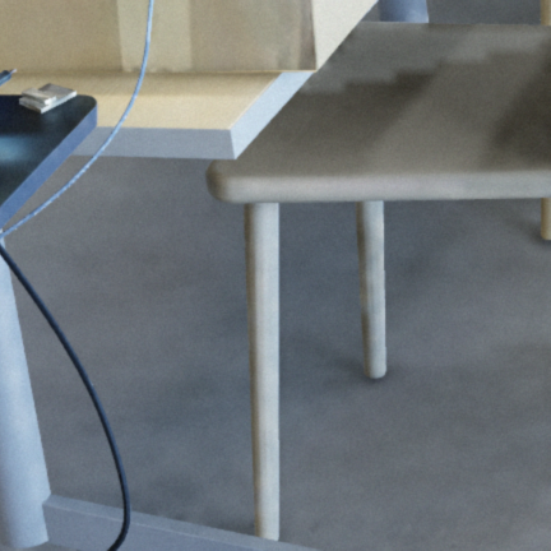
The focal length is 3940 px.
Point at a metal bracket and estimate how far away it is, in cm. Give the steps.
Location: (37, 101)
Endpoints: (21, 104), (73, 90)
Size in pixels = √((73 - 21)² + (104 - 90)²) = 54 px
True size ≈ 4.8 cm
Distance from the camera = focal length × true size / size in pixels = 3940 × 4.8 / 54 = 350.2 cm
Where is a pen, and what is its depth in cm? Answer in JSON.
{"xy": [1, 78], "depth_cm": 352.2}
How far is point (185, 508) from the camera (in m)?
4.434
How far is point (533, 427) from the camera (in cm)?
447.3
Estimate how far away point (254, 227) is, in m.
4.155
